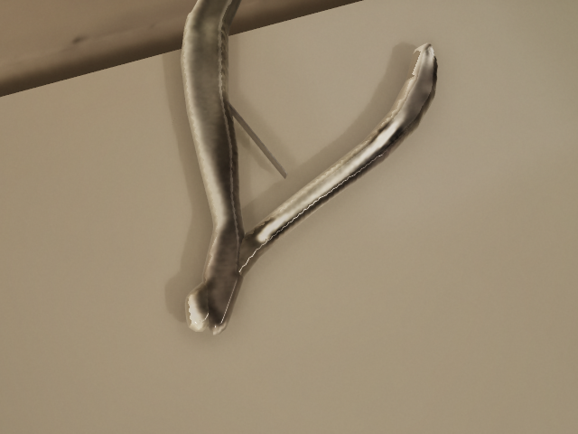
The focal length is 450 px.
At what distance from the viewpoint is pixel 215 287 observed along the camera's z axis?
10.8 centimetres

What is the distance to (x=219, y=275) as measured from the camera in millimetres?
108

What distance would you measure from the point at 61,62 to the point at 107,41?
43mm

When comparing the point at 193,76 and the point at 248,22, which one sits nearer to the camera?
the point at 193,76

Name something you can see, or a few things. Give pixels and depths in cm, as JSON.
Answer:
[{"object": "silver nippers", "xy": [231, 260], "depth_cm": 10.9}]

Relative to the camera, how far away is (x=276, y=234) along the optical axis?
112 millimetres

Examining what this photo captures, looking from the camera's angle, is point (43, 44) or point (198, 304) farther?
point (43, 44)

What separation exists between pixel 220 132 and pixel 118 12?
0.983ft

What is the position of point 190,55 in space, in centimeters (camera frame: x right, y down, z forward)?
(-2.6, -4.2, 11.8)

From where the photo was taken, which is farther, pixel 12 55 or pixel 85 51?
pixel 85 51

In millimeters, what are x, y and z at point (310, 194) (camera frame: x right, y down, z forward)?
(5, -6, 115)

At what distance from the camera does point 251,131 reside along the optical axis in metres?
0.117

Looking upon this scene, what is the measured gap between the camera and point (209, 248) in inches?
4.40

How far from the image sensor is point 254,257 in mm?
111

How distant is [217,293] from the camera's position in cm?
10.7

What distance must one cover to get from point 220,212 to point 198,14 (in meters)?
0.054

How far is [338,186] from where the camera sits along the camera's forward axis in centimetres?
11.7
